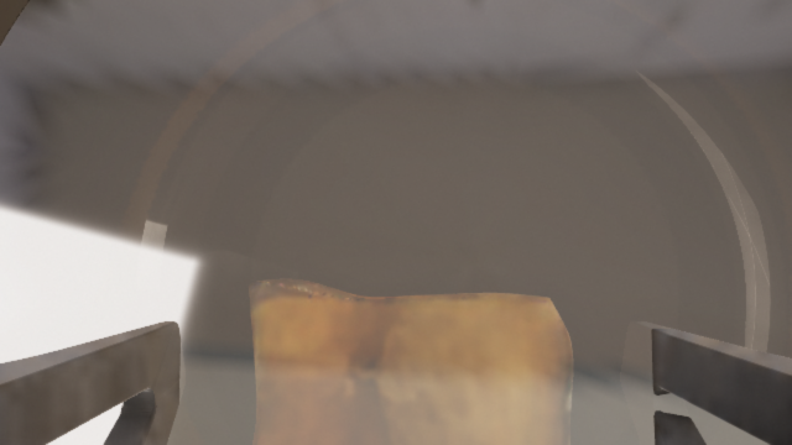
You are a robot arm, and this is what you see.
Operator: How far must the arm move sideways so the gripper is aligned with the spot at pixel (16, 14) in m? Answer in JSON. Use signs: + is left.
Robot: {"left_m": 0.082}
Operator: The gripper tips — how far from the spot at pixel (4, 36) in m? Answer in JSON.
Robot: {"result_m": 0.108}
Operator: how far ahead of the gripper tips is the spot at pixel (16, 14) along its axis
Answer in m. Answer in JSON.
Robot: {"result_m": 0.031}
Operator: In the tool frame, where vertically is the spot at pixel (16, 14) compared with the gripper's line of pointing in m? Answer in JSON. Positive means down.
Robot: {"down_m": -0.063}
